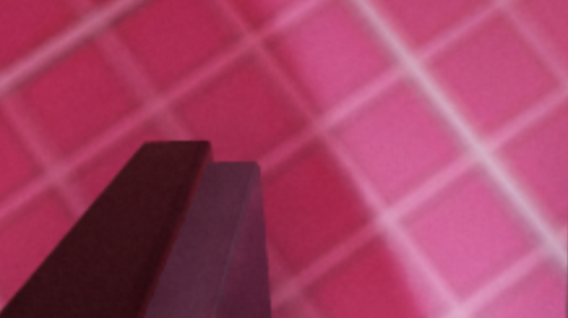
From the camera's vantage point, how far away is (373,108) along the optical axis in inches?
3.72

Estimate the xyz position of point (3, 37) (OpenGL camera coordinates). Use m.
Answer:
(-0.025, 0.011, -0.100)

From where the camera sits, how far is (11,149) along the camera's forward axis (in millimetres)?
97

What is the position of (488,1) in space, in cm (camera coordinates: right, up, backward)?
(1.8, 1.4, -9.6)

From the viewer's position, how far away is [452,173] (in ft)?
0.303

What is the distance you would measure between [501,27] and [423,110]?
11 mm

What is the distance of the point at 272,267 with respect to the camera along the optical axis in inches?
3.60

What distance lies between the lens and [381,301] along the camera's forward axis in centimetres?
9.0

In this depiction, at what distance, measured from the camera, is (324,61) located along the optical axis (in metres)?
0.096

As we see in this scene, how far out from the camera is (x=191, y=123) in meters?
0.096

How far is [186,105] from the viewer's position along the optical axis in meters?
0.096

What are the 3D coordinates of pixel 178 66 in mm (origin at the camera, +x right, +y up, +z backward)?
(-9, 8, -97)

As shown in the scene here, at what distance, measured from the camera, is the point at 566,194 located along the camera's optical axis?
0.298 ft
